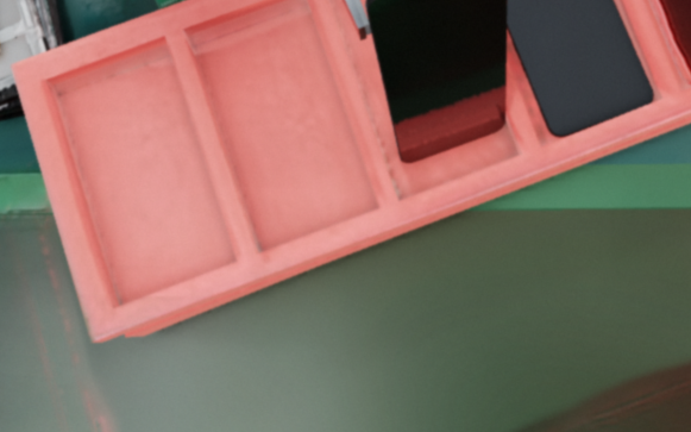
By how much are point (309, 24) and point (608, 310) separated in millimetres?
316

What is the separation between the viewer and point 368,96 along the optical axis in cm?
54.0

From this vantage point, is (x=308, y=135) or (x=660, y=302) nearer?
(x=308, y=135)

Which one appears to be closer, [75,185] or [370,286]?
[75,185]

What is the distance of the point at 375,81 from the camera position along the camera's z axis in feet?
1.777

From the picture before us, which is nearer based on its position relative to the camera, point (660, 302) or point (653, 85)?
point (653, 85)

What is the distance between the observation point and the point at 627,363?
0.585m

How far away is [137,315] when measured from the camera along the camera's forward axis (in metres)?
0.514

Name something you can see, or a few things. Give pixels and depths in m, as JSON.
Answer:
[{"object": "phone screen", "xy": [464, 50], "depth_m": 0.440}]

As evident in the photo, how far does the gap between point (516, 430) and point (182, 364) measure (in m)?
0.267

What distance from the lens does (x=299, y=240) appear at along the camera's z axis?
51.6 cm

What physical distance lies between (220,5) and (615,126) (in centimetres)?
28.7

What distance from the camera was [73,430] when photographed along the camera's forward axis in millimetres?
607

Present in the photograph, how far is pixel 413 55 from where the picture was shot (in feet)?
1.409

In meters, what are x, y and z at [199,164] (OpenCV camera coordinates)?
(-0.103, -0.036, 0.540)

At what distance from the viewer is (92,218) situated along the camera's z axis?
1.760 feet

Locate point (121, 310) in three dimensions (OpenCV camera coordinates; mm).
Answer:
(-151, 63, 516)

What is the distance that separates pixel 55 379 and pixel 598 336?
1.417 feet
